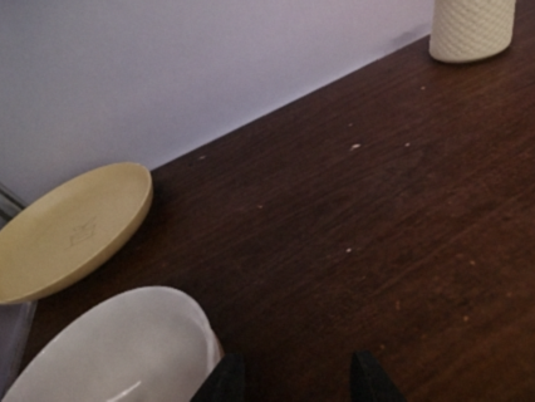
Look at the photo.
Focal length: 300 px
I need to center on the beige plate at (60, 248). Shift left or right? Left.
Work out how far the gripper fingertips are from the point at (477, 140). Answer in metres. Approx. 0.284 meters.
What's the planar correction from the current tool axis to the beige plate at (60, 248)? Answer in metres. Left by 0.270 meters; down by 0.101 meters.
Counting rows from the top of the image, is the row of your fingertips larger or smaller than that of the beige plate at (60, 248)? Larger.
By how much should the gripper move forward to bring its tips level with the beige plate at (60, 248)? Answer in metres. Approx. 0.231 meters.
